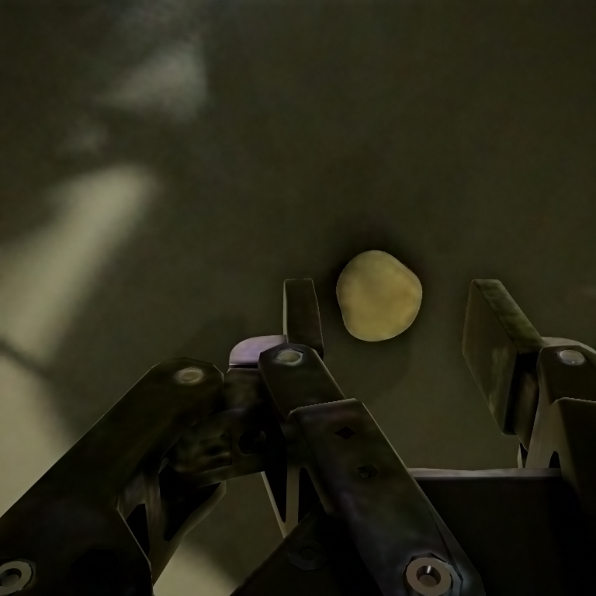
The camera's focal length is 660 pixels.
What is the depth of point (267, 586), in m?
0.080
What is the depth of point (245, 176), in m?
0.172
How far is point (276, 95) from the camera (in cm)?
16.3
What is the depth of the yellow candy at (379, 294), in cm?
18.5
